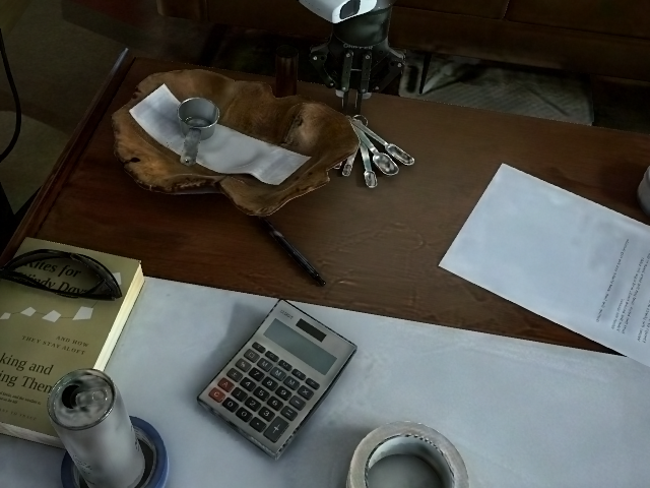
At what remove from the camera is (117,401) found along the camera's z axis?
548 millimetres

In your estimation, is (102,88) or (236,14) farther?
(236,14)

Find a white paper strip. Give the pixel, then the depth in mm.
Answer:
[232,154], 920 mm

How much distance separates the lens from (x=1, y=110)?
61.18 inches

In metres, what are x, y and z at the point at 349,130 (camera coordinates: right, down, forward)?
(0.033, -0.150, 0.915)

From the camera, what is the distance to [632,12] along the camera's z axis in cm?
134.0

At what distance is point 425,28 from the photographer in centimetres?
143.3

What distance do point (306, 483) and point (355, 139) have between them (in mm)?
441

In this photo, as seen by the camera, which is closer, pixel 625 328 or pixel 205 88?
pixel 625 328

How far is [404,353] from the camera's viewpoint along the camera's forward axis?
0.759 meters

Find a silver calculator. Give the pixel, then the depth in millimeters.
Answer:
[262,409], 692 millimeters

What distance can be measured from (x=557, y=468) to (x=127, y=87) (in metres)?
0.763

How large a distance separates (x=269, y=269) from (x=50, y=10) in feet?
4.409

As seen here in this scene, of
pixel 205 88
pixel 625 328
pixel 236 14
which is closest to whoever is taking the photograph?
pixel 625 328

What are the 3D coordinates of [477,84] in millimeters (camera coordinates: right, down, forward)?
(372, -387, 1681)

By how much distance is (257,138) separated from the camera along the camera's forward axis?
0.944 m

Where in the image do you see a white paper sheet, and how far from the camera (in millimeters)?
[534, 260], 855 millimeters

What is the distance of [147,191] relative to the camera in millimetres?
888

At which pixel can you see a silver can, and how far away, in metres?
(105, 461), 0.574 metres

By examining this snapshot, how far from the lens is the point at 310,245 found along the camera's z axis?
2.786ft

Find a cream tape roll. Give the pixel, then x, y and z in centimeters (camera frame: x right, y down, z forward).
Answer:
(449, 471), at (11.5, 21.0, 63.9)

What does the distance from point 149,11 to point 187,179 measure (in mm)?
1172
